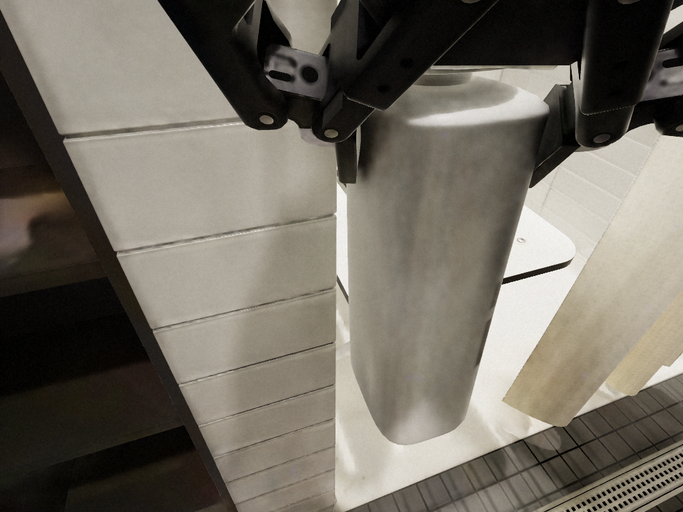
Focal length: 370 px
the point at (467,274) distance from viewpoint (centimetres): 15
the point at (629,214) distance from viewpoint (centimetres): 49
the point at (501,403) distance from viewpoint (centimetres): 86
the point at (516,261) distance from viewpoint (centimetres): 50
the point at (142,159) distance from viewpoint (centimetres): 21
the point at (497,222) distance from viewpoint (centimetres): 14
